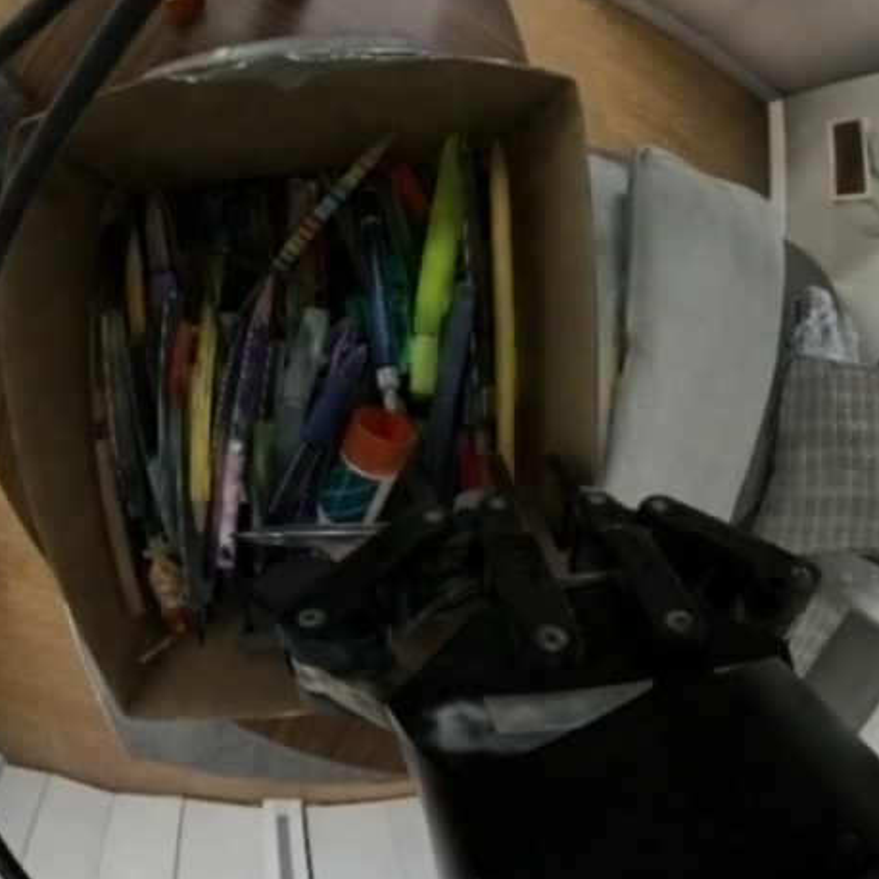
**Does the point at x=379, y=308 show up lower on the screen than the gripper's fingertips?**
no

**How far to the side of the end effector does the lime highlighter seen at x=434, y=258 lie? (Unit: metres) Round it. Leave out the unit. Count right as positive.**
-0.03

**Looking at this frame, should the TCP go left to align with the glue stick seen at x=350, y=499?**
yes

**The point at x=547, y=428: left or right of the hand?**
right

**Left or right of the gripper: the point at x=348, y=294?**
left

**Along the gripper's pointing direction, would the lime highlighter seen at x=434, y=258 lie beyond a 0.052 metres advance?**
no

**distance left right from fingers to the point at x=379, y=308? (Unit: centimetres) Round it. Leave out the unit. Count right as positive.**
-5

